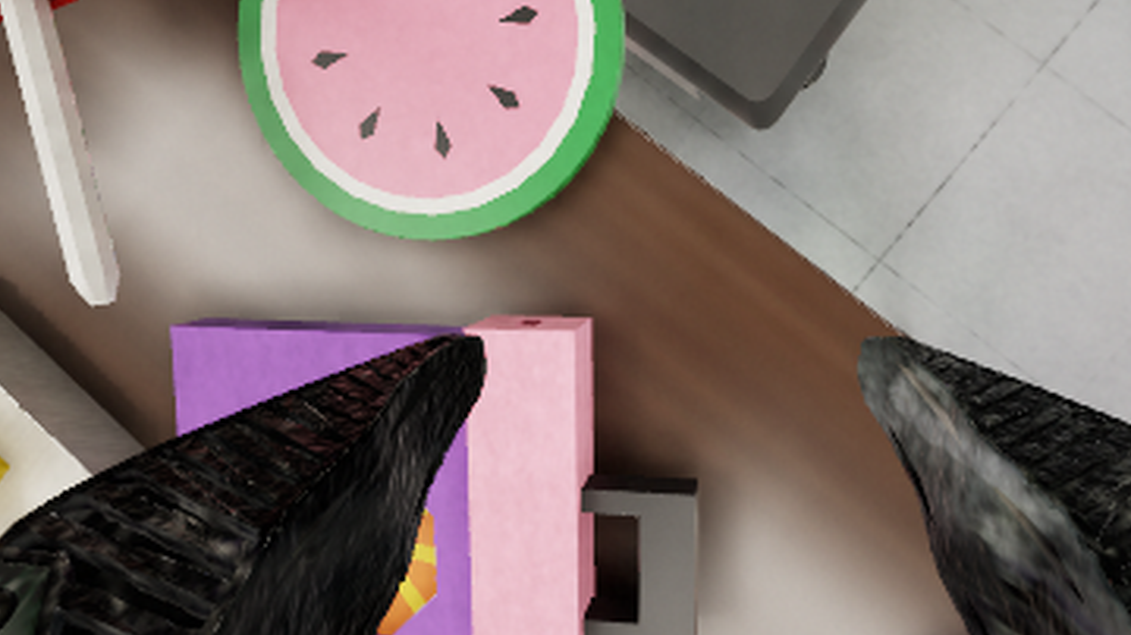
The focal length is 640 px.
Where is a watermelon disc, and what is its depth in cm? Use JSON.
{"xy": [387, 73], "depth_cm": 21.2}
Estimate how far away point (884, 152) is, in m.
1.065
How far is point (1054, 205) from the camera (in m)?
1.040
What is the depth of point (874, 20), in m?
1.049
